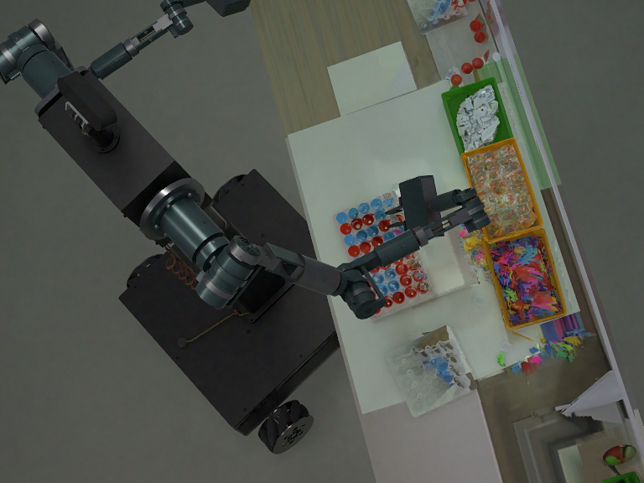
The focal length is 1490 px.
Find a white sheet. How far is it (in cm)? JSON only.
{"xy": [369, 85], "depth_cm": 387.1}
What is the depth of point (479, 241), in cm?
366.0
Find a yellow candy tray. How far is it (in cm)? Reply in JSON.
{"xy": [490, 240], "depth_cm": 358.2}
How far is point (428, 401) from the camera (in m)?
3.57
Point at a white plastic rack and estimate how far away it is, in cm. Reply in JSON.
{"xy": [437, 381], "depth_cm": 357.7}
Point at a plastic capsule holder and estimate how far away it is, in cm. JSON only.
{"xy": [417, 300], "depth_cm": 363.7}
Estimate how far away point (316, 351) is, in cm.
419.8
